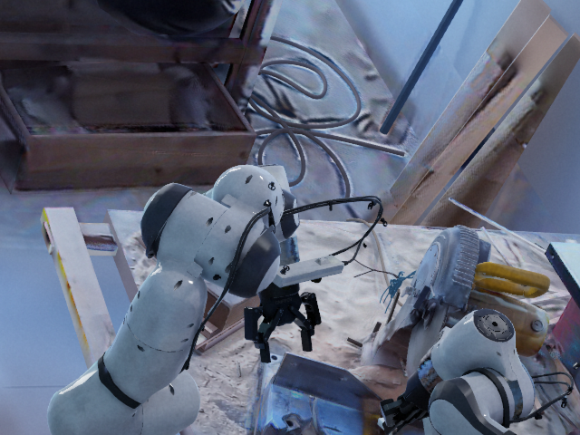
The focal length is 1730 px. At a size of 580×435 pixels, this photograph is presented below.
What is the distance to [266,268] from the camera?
2530 mm

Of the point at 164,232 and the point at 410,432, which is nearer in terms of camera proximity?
the point at 164,232

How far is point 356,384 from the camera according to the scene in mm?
3247

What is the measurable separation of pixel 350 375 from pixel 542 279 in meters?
0.44

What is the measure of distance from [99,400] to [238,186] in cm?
38.5

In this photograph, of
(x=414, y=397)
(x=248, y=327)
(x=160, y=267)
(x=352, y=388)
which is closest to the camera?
(x=160, y=267)

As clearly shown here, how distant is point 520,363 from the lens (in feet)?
8.84

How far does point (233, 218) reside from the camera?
254.9cm

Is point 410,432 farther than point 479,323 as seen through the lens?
Yes

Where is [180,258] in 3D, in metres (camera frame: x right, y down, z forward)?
(-0.160, 0.060, 2.539)

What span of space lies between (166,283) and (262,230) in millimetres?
167

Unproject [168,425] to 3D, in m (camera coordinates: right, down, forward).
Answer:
(-0.190, 0.325, 2.702)

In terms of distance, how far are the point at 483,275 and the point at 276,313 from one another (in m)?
0.37

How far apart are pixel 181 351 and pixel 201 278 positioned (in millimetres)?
114

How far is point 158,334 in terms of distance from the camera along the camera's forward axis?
253.1 cm

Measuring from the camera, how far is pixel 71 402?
8.589 ft

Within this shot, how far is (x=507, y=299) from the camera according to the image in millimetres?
3118

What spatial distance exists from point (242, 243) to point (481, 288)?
754mm

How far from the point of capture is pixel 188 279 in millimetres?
2521

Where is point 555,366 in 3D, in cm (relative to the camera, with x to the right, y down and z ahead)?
(56.6, 31.7, 368.5)

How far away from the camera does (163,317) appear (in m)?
2.52

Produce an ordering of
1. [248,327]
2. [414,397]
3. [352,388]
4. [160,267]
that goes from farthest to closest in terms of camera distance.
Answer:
1. [352,388]
2. [248,327]
3. [414,397]
4. [160,267]

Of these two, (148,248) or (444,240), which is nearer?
(148,248)
